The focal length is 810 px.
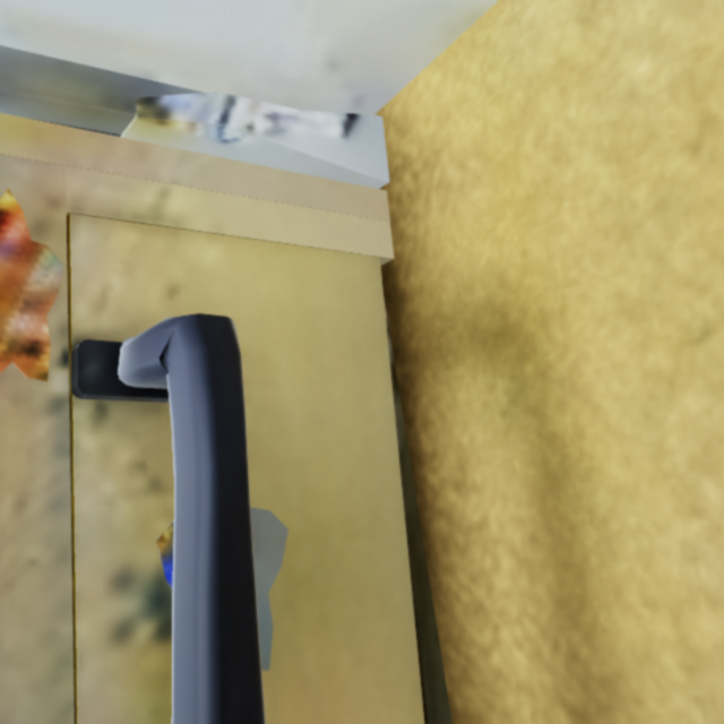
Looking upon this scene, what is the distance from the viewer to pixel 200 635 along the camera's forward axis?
0.847 ft

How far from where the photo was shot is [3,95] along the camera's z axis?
0.380 meters

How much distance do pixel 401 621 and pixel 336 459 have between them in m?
0.086

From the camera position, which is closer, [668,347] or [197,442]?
[197,442]

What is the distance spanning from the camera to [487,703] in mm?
381

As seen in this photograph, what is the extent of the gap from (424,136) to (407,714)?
0.958ft

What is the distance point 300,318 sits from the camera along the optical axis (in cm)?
40.4

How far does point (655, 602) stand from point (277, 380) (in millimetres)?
192

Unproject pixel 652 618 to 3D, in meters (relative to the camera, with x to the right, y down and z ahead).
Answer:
(0.111, 0.098, 0.308)

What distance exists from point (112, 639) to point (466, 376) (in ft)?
0.649

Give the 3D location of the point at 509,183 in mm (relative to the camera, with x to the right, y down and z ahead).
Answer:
(68, -83, 375)

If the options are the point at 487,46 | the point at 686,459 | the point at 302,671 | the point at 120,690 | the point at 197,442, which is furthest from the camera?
the point at 487,46

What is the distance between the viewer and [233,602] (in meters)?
0.262

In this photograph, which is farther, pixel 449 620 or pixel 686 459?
pixel 449 620

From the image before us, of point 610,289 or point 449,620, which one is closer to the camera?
point 610,289

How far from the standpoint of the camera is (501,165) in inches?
14.92

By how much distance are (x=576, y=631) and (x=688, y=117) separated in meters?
0.210

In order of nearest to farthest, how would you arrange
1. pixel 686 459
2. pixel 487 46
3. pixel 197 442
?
pixel 197 442
pixel 686 459
pixel 487 46

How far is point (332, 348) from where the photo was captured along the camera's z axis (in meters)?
0.411

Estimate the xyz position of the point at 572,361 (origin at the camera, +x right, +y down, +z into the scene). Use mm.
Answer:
(89, 0, 342)

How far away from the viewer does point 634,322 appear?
12.48 inches

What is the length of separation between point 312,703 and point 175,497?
0.138 m

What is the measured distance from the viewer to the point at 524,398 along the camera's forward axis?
36.5 cm
